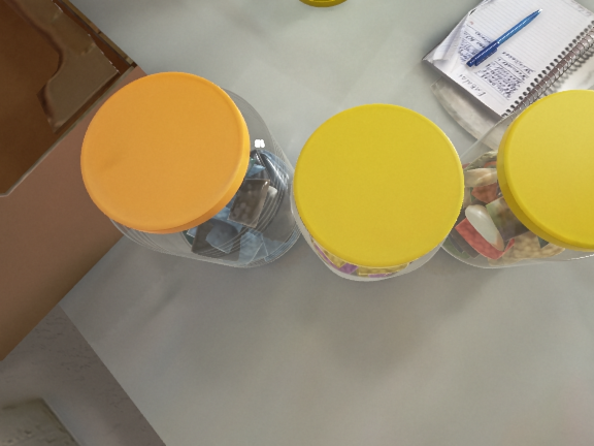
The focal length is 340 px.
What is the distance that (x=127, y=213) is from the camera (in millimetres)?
235

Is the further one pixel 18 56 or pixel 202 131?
pixel 18 56

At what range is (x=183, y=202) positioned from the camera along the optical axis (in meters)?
0.23

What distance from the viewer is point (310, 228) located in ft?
0.74

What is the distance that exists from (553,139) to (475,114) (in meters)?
0.22

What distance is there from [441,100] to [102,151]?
39.1cm

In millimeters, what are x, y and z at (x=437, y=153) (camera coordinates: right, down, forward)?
(97, -48, 222)

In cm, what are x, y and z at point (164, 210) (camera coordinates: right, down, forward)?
(-8.5, -0.8, 23.1)

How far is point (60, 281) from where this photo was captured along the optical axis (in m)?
0.43

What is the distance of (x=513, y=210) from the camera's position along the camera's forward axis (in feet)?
0.73

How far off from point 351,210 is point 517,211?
11.6 cm

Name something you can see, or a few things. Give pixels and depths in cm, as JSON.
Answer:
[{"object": "white spiral notebook", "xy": [521, 76], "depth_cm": 40.5}, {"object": "blue pen", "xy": [526, 21], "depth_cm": 41.8}]

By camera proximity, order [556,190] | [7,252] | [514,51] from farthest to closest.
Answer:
[514,51]
[7,252]
[556,190]

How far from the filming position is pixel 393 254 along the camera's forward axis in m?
0.21

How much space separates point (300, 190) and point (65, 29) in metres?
0.28

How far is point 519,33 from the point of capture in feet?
1.38

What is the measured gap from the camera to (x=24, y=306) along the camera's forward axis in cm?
41.8

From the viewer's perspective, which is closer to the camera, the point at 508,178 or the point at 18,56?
the point at 508,178
